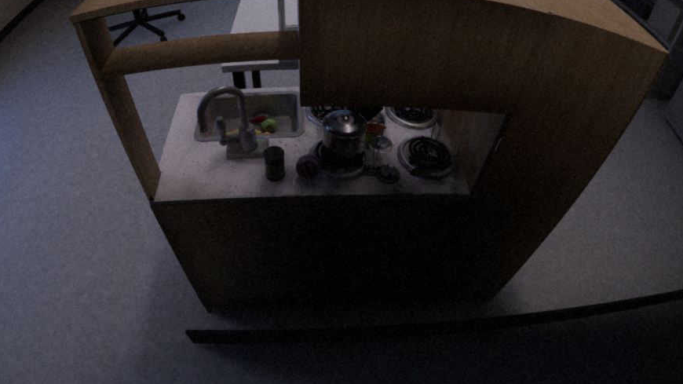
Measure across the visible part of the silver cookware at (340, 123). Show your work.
Physical size ≈ 8.8 cm
Opposite edges: (323, 123), (366, 123)
Size in the image = 366 - 323 = 43 px
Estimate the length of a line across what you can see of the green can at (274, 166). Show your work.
Physical size ≈ 7.4 cm
Opposite edges: (273, 146), (275, 181)
Size in the image = sqrt((275 - 273)^2 + (181 - 146)^2) = 35 px
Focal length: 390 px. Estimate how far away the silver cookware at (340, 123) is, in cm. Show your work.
Distance from the camera = focal length * physical size / size in the image = 390 * 8.8 / 43 = 79.8 cm
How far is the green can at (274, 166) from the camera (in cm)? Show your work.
Distance from the camera = focal length * physical size / size in the image = 390 * 7.4 / 35 = 82.5 cm
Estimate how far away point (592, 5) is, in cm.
48.0
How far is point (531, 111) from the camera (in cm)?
57.5
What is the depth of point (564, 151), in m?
0.651
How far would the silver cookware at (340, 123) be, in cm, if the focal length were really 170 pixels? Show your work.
Distance from the camera = focal length * physical size / size in the image = 170 * 8.8 / 43 = 34.8 cm
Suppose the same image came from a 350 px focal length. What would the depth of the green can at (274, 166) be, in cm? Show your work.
Distance from the camera = focal length * physical size / size in the image = 350 * 7.4 / 35 = 74.0 cm
